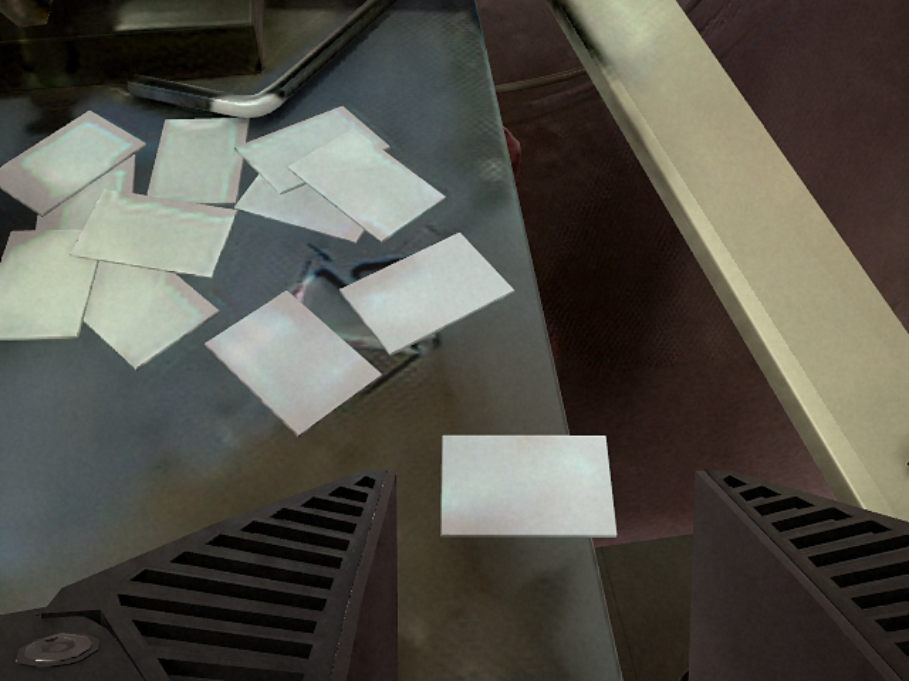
Q: In this image, is the surface at (x=220, y=359) less than 0.04 meters from the tips of the fingers?
(A) Yes (B) No
A: B
Q: To point directly at the surface at (x=49, y=256), which way does the arm need to shift in the wrist camera view, upward or downward?
(A) up (B) down
A: A
Q: How far is the surface at (x=179, y=261) from the end of the gripper fingers?
(A) 0.10 meters (B) 0.06 meters
A: A
Q: Horizontal alignment with the surface at (x=49, y=256) requires moving which way, left or right?
(A) left (B) right
A: A
Q: would 0.13 meters of forward travel leave the gripper short of the surface at (x=49, y=256)
(A) Yes (B) No
A: B
